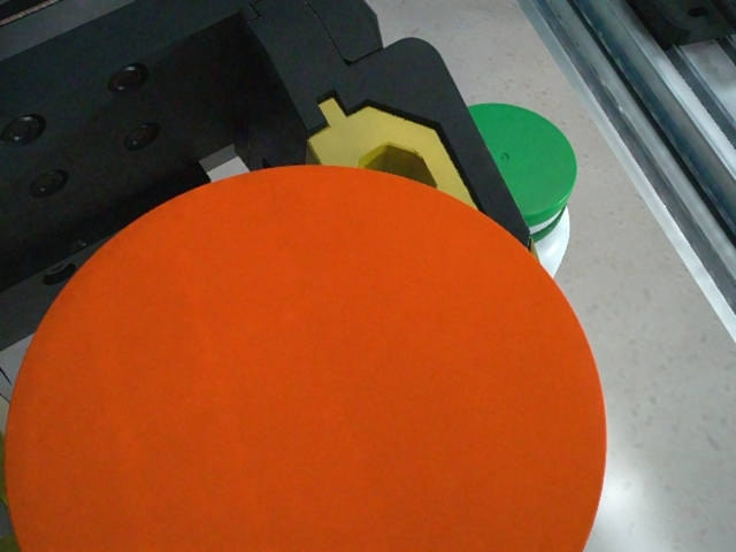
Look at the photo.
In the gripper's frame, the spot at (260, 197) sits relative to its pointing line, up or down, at 27 mm up.
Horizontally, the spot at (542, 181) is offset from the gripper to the right.
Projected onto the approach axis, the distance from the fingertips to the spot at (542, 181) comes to 137 mm.
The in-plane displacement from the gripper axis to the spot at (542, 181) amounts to 49 mm to the right and 16 mm down.
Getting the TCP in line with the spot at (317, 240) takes 1 mm to the left and 24 mm up.
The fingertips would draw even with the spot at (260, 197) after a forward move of 12 mm.
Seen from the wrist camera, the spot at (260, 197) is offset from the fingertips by 7 mm to the left.
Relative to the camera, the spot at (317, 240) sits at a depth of 77 mm.
